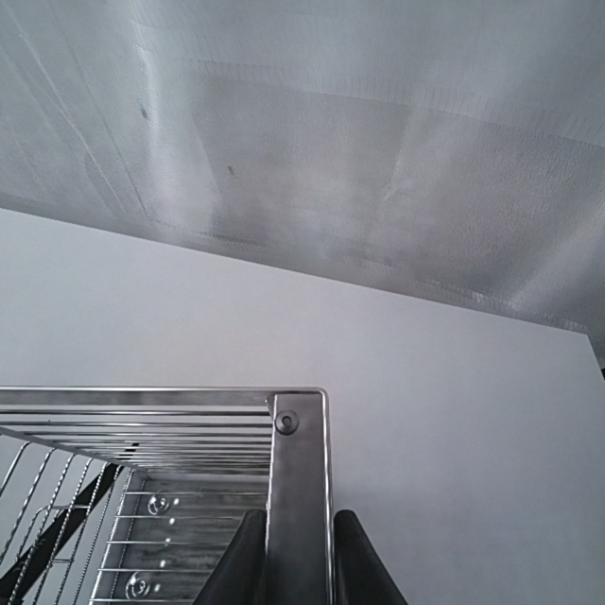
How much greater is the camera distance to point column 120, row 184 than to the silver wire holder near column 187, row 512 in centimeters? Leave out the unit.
26.1
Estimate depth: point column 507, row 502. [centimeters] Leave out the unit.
28.5
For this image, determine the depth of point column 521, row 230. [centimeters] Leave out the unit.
37.9
